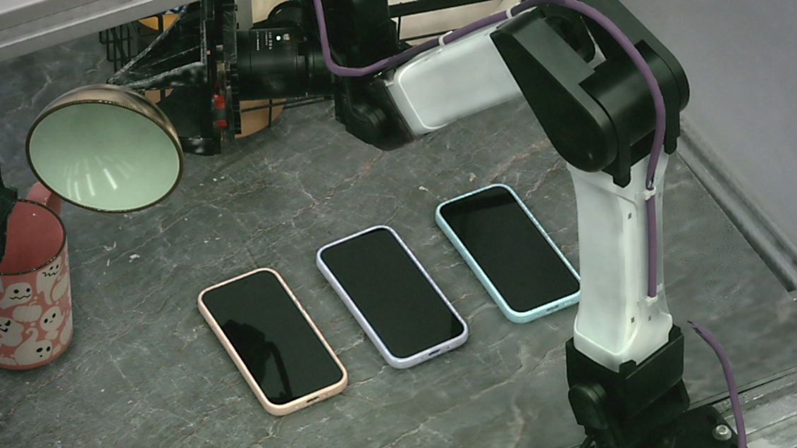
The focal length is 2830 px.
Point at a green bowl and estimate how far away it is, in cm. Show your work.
Position in the image: (98, 169)
Edges: (25, 148), (181, 148)
Size in pixels = 181 - 25 = 156 px
Physical size: about 12.4 cm
Depth = focal length * physical size / size in pixels = 2830 * 12.4 / 156 = 224.9 cm
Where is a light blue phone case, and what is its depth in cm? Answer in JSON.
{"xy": [480, 275], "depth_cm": 244.4}
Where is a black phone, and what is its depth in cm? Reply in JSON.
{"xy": [378, 261], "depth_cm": 244.7}
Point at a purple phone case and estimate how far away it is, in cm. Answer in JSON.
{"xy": [347, 302], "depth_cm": 241.5}
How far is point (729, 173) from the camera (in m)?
2.609
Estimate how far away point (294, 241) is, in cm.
247.9
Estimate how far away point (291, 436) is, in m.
2.322
